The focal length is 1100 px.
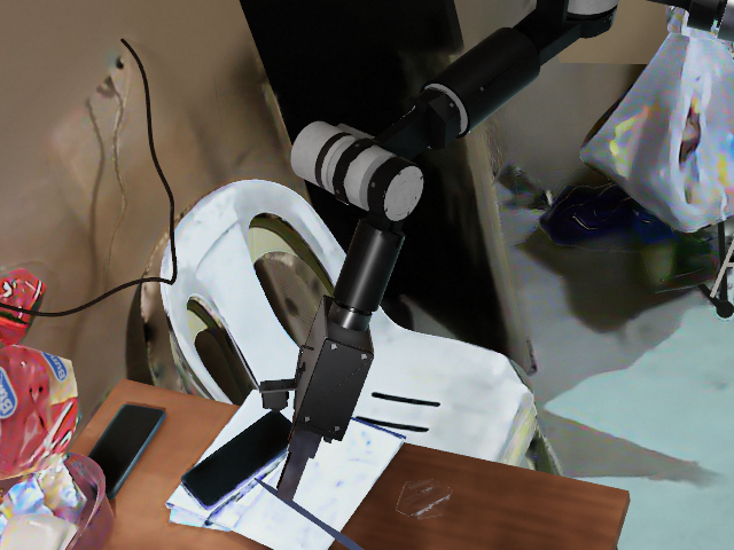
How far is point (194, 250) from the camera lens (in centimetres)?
166.6

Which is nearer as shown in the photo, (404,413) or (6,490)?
(6,490)

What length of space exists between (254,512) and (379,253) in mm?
557

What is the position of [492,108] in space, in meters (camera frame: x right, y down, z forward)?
(0.119, -0.158, 1.037)

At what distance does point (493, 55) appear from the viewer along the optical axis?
1.037 metres

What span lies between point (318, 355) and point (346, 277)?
77 millimetres

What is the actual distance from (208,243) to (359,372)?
2.643 ft

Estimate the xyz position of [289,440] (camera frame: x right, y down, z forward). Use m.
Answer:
(-0.072, 0.154, 1.015)

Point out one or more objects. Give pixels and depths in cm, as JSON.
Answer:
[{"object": "black phone", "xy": [263, 432], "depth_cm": 146.4}, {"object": "white plastic chair", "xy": [220, 219], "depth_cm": 170.4}, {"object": "clear plastic wrapper", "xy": [428, 495], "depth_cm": 131.7}, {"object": "long thin strip", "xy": [293, 504], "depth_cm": 102.2}]

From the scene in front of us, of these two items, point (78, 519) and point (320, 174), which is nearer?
point (320, 174)

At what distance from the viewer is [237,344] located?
69.80 inches

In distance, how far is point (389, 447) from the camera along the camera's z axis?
140.2 cm

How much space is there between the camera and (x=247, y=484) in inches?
55.75

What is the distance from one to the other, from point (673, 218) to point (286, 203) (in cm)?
77.3

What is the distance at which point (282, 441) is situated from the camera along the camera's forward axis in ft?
4.733

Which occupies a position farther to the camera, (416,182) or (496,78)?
(496,78)

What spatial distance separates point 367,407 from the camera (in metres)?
1.868

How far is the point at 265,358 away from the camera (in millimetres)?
1840
